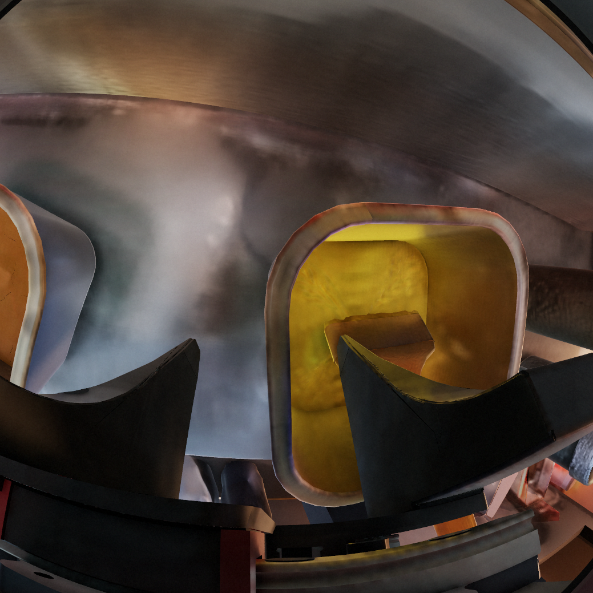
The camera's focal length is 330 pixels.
Is it point x=416, y=323 or point x=186, y=13 that's farther from the camera? Point x=416, y=323.
How far is point x=374, y=383 from me, looking through this camera? Use inches. ~3.8 inches.
Tell me whether point x=297, y=333 is closer to the camera than point x=360, y=99. (yes/no) No.
what depth is point x=208, y=83 at
Use inches. ~5.7 inches.
What distance separates point x=305, y=463 from the camera? Use inches. ~5.7 inches.
